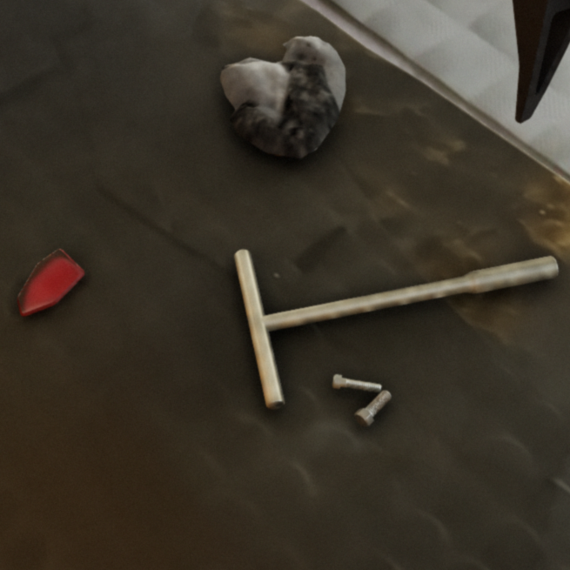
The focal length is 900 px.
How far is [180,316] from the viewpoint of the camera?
0.493m

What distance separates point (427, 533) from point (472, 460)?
0.044 meters

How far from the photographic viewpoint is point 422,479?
1.428 ft

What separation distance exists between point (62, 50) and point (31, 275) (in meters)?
0.193

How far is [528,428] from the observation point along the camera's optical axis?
44.9cm

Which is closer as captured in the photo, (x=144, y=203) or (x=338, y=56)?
(x=144, y=203)

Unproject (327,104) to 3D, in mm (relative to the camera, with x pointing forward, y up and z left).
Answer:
(557, 112, -27)

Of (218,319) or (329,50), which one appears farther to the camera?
(329,50)

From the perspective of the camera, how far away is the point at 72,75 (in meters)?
0.605

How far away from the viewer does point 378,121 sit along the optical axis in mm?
572

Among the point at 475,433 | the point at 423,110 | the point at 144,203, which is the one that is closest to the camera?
the point at 475,433

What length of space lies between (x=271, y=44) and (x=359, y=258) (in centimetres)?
19.2

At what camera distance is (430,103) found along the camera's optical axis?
1.901 ft

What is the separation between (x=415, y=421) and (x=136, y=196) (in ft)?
0.715

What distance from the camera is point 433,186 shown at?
54.0 cm

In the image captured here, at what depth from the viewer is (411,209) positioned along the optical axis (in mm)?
530

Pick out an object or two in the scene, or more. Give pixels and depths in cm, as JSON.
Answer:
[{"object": "red plastic scrap", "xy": [61, 275], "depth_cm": 50.7}, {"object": "screw", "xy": [351, 384], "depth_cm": 46.0}, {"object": "hex bolt", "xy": [364, 416], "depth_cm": 44.5}]

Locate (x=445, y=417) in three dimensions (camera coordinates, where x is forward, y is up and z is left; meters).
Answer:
(0.454, -0.067, -0.081)
